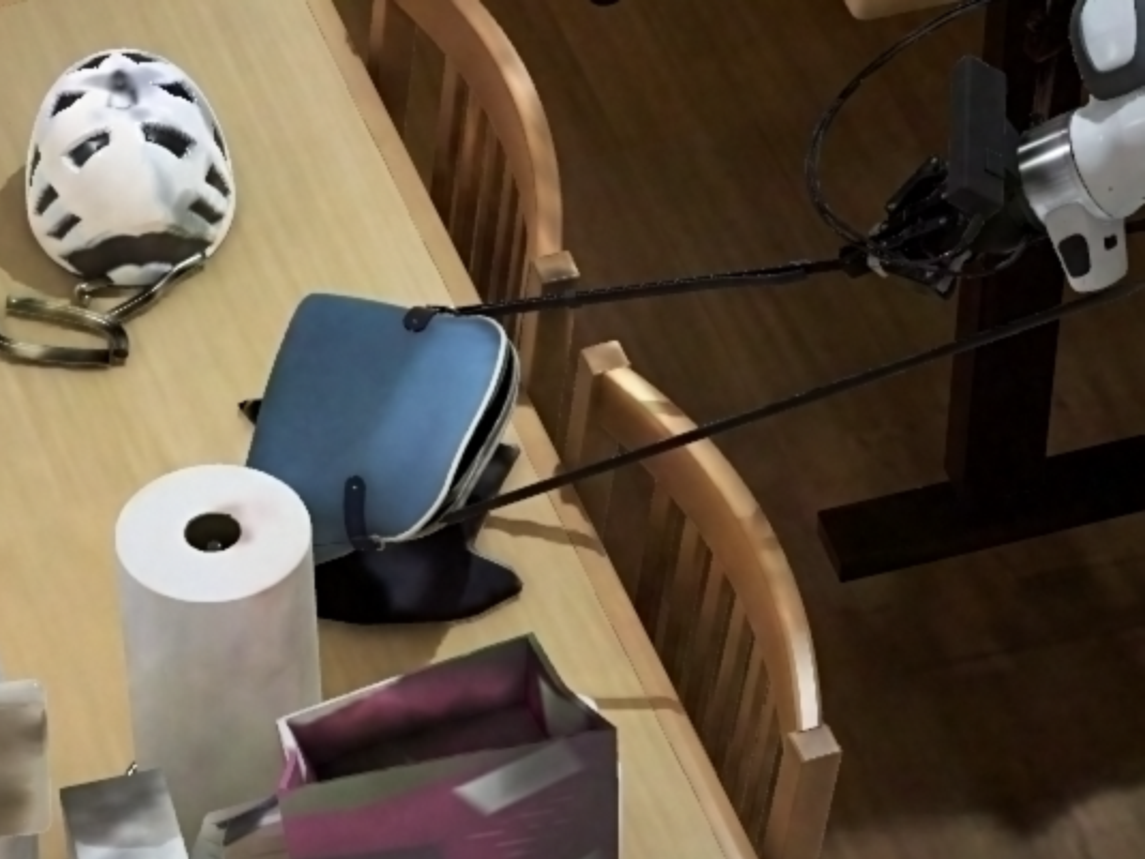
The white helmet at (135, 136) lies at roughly 4.38 m from the camera.
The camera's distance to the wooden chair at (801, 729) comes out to 3.92 m.
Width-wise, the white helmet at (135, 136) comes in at 0.17 m.
